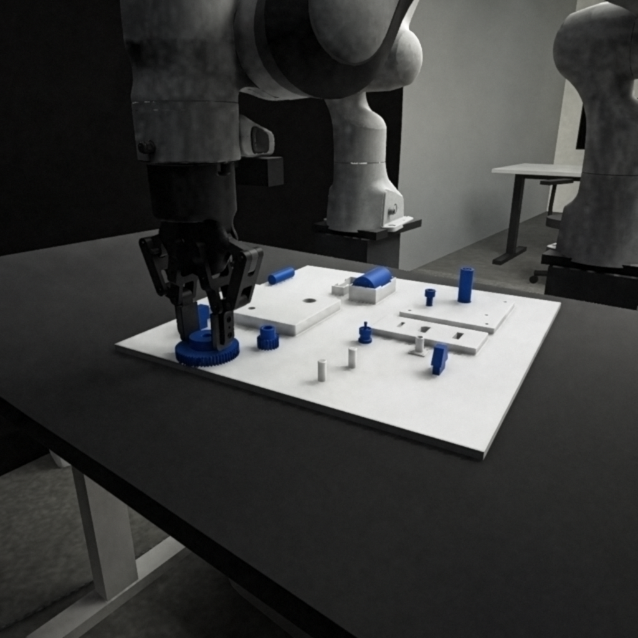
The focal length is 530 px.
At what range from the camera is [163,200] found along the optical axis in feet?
1.452

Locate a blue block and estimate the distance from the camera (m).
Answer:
(439,361), 0.475 m

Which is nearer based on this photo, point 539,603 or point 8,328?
point 539,603

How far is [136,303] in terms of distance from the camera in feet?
2.306

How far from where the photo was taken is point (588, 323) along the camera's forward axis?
0.627 m

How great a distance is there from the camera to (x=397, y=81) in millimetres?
1006

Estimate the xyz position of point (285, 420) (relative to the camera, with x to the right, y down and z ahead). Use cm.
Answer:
(-2.7, 8.1, 42.2)

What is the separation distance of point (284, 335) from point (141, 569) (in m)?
0.988

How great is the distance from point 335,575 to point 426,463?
0.387 feet

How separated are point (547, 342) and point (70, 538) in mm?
1359

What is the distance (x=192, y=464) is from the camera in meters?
0.367

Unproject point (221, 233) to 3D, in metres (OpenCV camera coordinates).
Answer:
(-0.085, -0.075, 0.458)

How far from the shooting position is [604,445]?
1.268 ft

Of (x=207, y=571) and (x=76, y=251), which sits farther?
(x=207, y=571)

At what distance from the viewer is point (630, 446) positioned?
0.386m

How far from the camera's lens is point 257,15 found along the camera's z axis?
0.376m

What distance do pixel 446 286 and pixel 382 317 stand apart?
0.167m

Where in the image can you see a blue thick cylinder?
(380, 273)

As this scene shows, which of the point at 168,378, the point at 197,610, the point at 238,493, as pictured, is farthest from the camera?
the point at 197,610
